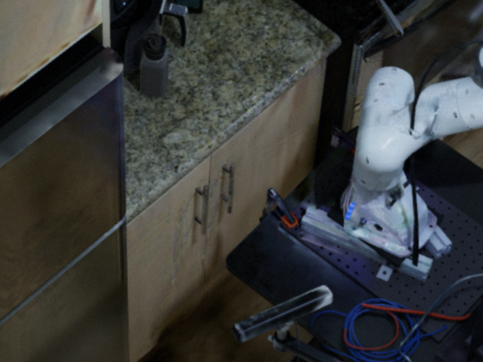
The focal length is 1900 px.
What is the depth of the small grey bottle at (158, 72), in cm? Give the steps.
Physical size ~ 6.8 cm
Edge pixels: (140, 72), (168, 72)
Size in pixels = 168 - 140 = 28 px
Distance from the camera = focal length * physical size / size in pixels = 1900 * 6.8 / 28 = 461.4 cm
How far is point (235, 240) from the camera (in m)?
4.94
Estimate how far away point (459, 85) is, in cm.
392.9
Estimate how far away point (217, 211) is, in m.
4.71
